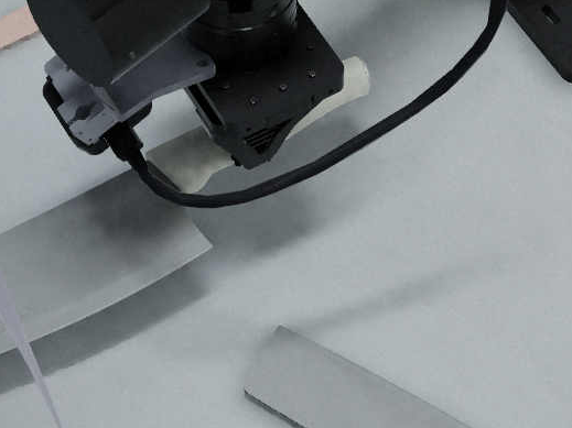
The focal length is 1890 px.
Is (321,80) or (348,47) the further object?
(348,47)

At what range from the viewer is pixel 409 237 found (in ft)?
3.34

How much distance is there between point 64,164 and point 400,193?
0.611 feet

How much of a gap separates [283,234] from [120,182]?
0.10m

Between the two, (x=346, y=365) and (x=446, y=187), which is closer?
(x=346, y=365)

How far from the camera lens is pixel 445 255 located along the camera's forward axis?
1.01 m

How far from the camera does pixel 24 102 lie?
106.7cm

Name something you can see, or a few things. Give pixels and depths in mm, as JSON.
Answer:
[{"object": "grey bladed knife", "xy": [379, 408], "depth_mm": 956}]

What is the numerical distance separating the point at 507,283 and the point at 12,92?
30.0 centimetres

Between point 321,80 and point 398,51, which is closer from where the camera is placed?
point 321,80

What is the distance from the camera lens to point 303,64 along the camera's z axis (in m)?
0.90

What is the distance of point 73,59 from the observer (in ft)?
2.71

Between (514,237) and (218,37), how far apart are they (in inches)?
8.94

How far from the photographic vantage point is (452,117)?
3.478ft

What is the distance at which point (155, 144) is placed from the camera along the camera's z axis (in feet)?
3.45

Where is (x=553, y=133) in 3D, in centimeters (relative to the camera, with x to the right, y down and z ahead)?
(14.9, -4.5, 105.4)

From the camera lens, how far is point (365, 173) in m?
1.04

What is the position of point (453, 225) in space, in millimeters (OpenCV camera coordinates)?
(90, 6, 1021)
